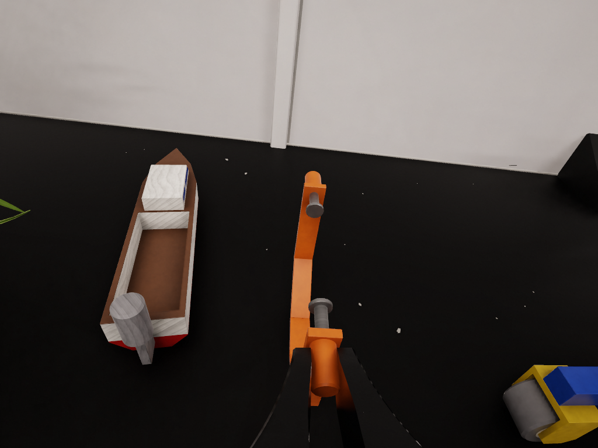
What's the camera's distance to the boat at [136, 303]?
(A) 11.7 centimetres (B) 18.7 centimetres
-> (B)
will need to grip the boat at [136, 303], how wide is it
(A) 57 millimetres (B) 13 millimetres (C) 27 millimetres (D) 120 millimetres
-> (A)
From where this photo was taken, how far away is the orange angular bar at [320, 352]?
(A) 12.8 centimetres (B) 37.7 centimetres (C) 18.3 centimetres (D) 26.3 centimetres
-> (A)
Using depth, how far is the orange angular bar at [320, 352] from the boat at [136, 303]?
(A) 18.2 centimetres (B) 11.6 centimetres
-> (B)
